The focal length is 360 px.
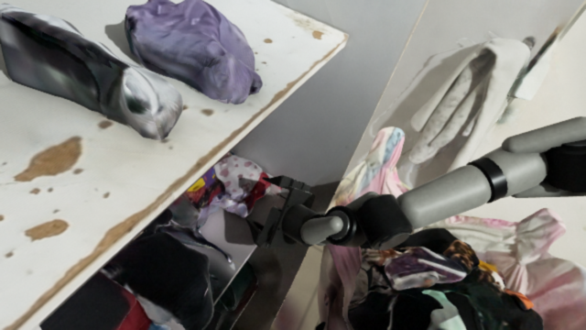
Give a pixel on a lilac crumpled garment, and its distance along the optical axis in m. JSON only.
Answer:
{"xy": [200, 31], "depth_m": 0.329}

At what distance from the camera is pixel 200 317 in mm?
532

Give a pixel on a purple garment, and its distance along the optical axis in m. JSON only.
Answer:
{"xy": [427, 274], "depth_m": 0.930}

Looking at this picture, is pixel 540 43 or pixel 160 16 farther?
pixel 540 43

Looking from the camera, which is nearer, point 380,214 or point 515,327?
point 380,214

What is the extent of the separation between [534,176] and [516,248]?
0.67m

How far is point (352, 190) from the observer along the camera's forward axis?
1.12 meters

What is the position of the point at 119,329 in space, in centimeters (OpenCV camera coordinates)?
(-22.6, 21.4, 46.2)

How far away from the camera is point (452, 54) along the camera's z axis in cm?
136.2

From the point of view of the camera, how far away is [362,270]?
1.00 meters

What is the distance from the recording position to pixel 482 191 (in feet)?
1.58

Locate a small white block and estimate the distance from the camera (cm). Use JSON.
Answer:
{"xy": [526, 86], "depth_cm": 117.0}

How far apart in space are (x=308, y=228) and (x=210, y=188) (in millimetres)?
225

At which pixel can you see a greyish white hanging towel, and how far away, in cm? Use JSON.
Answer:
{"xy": [478, 109], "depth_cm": 121.7}

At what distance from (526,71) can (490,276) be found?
69.5 centimetres

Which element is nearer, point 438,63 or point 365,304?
point 365,304

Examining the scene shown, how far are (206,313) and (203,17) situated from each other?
42.2 cm

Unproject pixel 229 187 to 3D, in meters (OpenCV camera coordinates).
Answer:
(-0.127, 0.045, 0.711)

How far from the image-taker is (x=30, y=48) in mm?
259

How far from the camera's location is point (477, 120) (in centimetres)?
123.8

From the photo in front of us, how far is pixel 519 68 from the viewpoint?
3.603 feet
